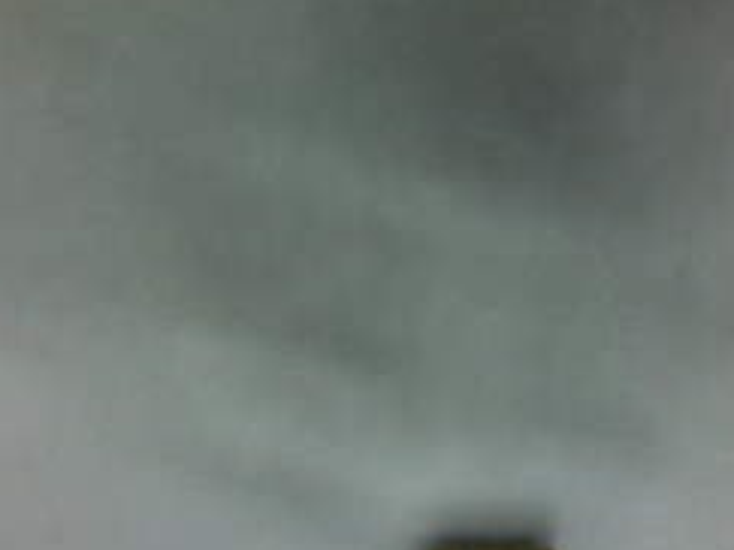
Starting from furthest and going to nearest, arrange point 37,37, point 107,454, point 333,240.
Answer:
point 107,454 → point 333,240 → point 37,37

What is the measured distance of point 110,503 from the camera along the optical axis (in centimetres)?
20.5

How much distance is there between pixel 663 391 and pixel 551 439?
0.085 ft

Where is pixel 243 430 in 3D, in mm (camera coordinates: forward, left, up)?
(196, 27, -34)

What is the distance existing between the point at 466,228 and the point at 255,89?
0.047 metres

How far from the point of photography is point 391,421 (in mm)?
198

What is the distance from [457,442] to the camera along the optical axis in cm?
20.2

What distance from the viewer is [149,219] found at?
0.169 metres

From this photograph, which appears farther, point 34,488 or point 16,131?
point 34,488

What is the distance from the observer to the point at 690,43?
159 mm

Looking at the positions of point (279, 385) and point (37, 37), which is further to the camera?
point (279, 385)

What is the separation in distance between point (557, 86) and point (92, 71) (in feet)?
0.258

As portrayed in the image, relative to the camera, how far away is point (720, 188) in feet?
0.571

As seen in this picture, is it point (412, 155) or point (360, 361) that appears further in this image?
point (360, 361)

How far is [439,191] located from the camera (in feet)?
0.558

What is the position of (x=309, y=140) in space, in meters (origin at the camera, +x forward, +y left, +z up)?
(0.163, 0.010, 0.023)

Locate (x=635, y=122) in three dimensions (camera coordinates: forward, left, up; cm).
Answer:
(16.6, -4.7, 2.7)

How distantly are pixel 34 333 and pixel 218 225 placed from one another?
1.76 inches

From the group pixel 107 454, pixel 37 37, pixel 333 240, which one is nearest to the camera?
pixel 37 37

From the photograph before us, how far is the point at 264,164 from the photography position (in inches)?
6.48

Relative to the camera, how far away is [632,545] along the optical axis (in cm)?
22.4

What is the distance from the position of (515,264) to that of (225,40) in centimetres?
6.9

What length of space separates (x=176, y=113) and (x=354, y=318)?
53 mm
